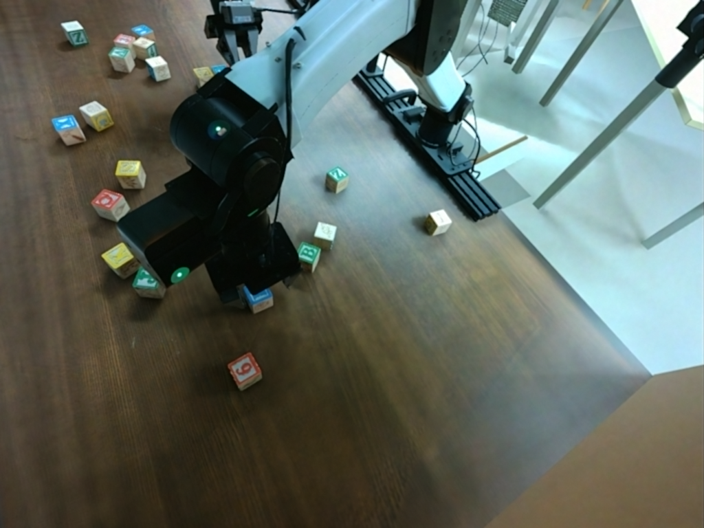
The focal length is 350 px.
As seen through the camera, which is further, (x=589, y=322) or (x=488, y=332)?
(x=589, y=322)

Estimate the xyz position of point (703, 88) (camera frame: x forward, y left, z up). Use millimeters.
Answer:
(1188, -1190, 595)

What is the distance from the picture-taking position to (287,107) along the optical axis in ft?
0.842

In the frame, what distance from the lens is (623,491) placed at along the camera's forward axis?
1.089 ft

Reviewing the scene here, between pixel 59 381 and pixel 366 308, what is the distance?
386 millimetres

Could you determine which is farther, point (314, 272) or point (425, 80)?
point (314, 272)

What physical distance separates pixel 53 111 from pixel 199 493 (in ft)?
2.210

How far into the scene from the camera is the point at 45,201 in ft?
1.721

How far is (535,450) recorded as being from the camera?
0.461 m

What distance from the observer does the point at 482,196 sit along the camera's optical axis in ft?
2.197

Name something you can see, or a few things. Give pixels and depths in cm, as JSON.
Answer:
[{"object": "wooden alphabet block", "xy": [126, 177], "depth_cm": 54.0}, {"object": "red block", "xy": [249, 370], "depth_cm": 42.2}]

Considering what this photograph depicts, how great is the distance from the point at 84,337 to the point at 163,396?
128 millimetres

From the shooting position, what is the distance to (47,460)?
0.368 meters

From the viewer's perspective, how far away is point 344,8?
0.927 feet

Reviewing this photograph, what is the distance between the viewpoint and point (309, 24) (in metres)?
0.281

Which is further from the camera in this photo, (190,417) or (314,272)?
(314,272)

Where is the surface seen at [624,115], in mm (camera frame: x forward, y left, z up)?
(1346, -1046, 571)

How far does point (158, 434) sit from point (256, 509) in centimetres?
13.7
